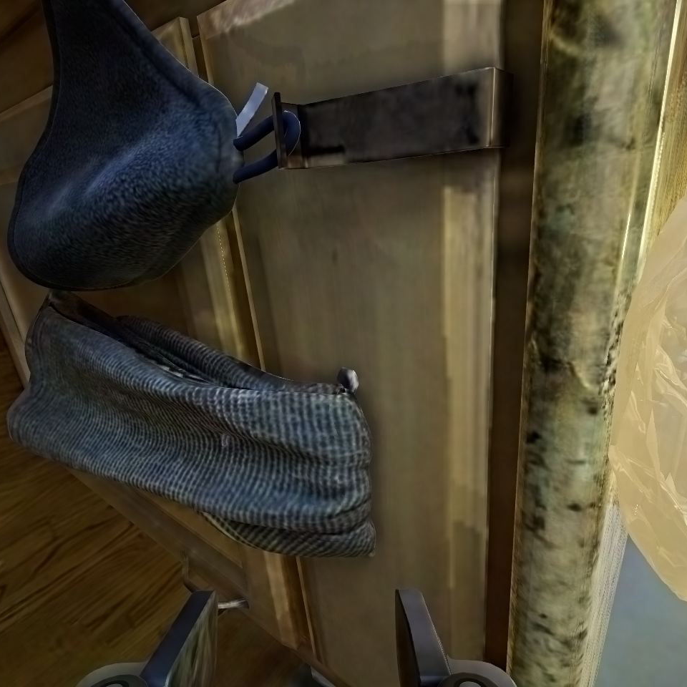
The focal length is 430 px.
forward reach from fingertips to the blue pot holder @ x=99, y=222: 9.6 centimetres
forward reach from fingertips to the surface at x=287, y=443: 8.9 centimetres
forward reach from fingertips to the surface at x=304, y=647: 30.1 centimetres
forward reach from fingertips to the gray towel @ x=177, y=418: 13.2 centimetres
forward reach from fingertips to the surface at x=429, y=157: 2.7 centimetres
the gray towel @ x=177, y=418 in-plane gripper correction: Left: 8.5 centimetres and up: 4.6 centimetres
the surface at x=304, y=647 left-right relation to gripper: Left
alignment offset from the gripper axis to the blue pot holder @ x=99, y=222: Left: 11.7 centimetres and up: 15.2 centimetres
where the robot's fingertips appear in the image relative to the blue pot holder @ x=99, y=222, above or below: Below
